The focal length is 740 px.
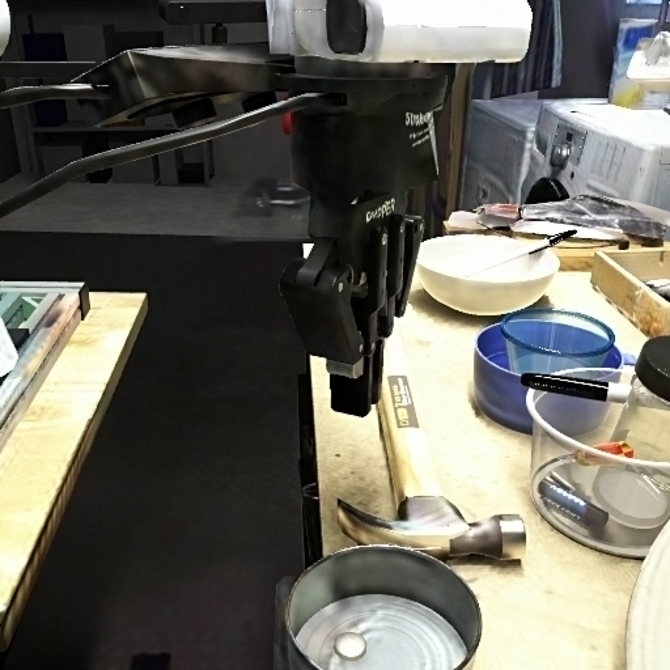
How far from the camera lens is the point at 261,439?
224.2 centimetres

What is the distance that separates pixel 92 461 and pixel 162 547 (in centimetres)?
45.3

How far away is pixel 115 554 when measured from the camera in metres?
1.750

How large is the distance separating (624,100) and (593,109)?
0.309 ft

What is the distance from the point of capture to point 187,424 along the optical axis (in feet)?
7.557

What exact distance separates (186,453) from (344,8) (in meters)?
1.989

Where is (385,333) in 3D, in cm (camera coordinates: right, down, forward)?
(2.7, -0.1, 39.5)

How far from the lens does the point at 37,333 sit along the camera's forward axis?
34.36 inches

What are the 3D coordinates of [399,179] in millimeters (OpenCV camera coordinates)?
(29, -69, 329)

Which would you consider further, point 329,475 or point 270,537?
point 270,537

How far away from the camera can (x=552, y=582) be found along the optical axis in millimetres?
391

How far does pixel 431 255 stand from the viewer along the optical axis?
0.773 meters

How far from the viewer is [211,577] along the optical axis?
5.542 feet

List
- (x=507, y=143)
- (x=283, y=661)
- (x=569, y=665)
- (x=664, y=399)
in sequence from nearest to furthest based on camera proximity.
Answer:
(x=569, y=665) < (x=664, y=399) < (x=283, y=661) < (x=507, y=143)

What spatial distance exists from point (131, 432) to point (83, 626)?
0.777 meters

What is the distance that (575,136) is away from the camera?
1.567 m

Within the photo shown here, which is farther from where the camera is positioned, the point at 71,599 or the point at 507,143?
the point at 507,143
